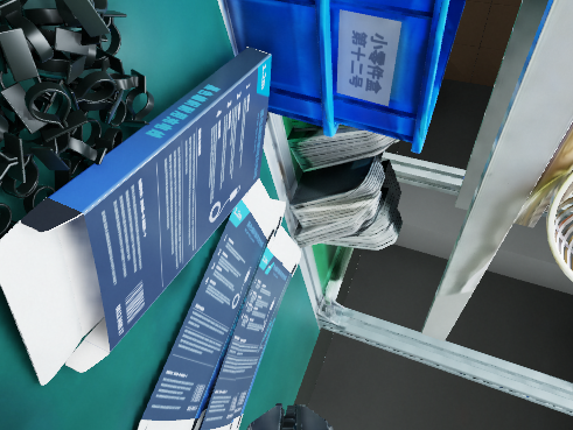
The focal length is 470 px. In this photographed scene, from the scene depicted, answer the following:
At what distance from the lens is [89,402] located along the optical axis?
250 mm

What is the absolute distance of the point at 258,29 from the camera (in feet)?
0.917

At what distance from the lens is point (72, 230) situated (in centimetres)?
18.8

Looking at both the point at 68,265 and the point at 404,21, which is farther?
the point at 404,21

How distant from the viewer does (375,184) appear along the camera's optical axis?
417 millimetres

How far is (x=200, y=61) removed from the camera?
0.858ft

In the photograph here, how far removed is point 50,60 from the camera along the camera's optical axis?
0.156m

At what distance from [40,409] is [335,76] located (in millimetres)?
237

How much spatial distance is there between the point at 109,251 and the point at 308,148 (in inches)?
10.89

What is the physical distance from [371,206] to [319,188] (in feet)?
0.179

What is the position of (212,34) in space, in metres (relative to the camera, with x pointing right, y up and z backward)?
(-0.042, 0.103, -0.266)

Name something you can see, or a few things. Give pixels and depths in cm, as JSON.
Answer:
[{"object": "grey flat cartons", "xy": [305, 239], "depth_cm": 51.5}, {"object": "open carton", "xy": [126, 198], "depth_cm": 18.7}, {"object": "black ring clip", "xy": [13, 142], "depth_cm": 14.3}]

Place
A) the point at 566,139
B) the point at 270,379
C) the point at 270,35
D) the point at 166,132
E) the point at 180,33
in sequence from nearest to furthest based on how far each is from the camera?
the point at 166,132 < the point at 180,33 < the point at 270,35 < the point at 566,139 < the point at 270,379

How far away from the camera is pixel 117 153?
191 mm

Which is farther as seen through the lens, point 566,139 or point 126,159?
point 566,139

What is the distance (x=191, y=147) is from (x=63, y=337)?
4.09 inches

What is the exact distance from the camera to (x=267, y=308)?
18.84 inches

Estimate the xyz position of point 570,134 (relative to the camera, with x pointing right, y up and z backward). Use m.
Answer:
(0.189, 0.054, -0.311)
